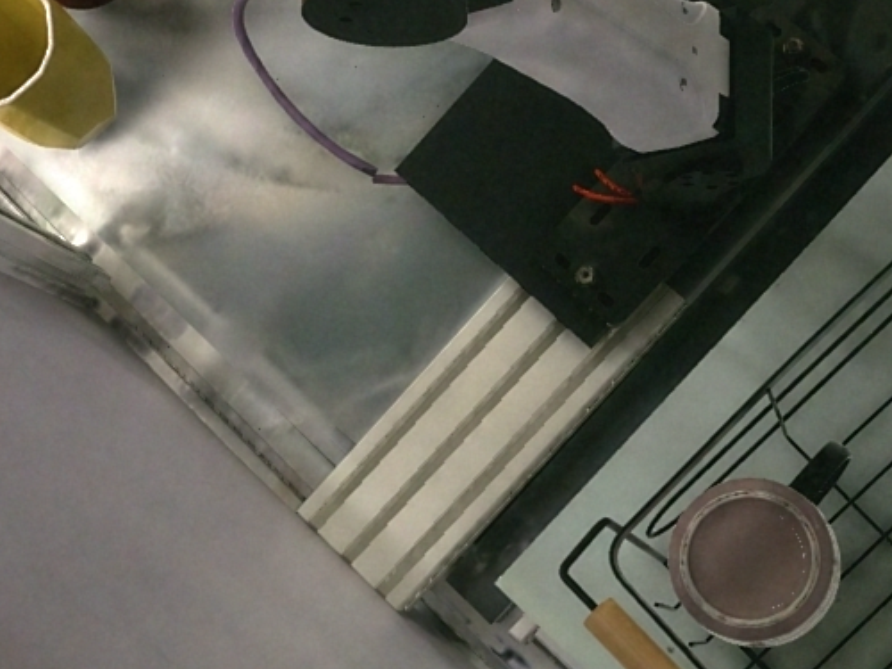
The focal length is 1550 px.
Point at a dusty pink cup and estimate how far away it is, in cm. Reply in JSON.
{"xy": [743, 555], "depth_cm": 78.5}
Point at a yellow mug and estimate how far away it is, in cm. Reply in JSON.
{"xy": [18, 74], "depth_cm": 100.1}
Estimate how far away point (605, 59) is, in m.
0.67
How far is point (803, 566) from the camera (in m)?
0.78
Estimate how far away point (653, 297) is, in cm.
92.7
